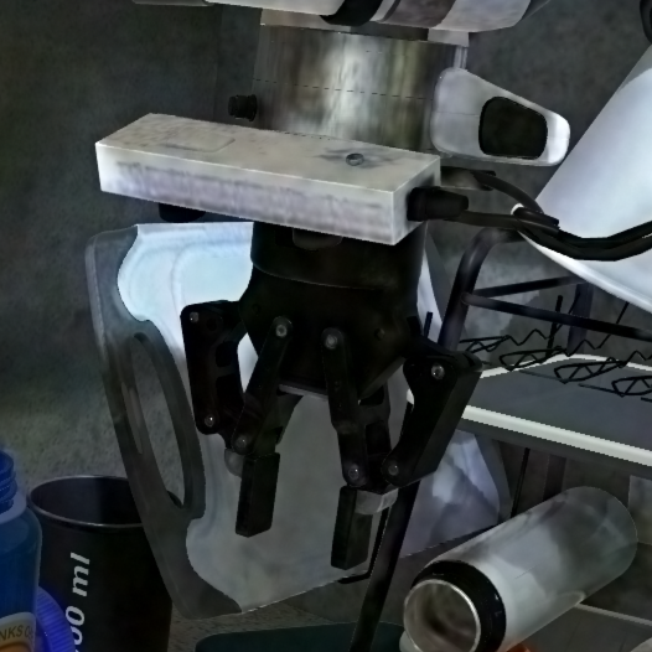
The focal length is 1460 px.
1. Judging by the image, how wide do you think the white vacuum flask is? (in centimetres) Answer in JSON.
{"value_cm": 6.9}
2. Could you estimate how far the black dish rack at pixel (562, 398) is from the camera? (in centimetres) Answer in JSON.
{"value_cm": 97.1}
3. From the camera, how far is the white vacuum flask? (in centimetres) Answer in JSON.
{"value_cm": 95.6}
